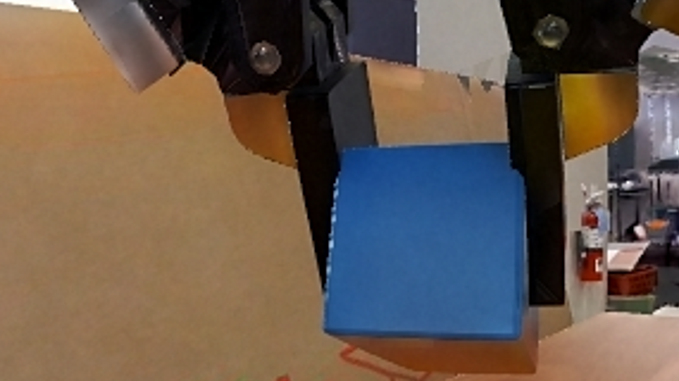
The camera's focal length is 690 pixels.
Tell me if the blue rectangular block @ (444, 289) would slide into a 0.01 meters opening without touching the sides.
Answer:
No
